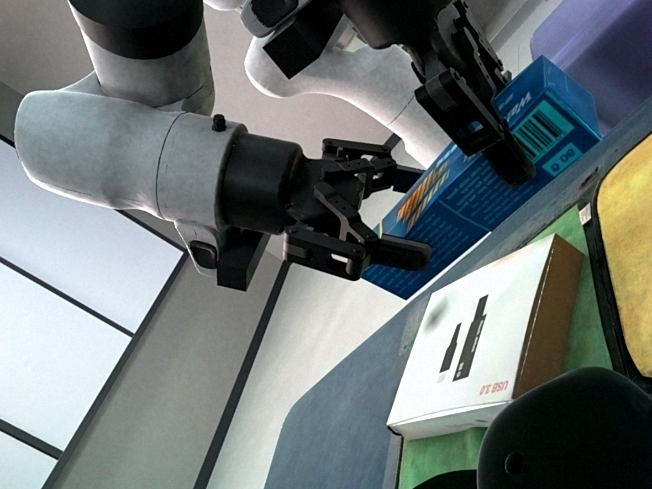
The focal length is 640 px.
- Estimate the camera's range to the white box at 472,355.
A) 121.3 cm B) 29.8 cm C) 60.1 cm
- C)
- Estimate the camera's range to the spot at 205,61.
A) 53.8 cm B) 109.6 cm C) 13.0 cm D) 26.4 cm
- A)
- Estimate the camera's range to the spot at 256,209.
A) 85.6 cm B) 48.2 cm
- B)
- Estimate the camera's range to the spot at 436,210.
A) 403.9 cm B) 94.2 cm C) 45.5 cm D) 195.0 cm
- C)
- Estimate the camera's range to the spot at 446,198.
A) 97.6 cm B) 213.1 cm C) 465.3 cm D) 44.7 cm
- D)
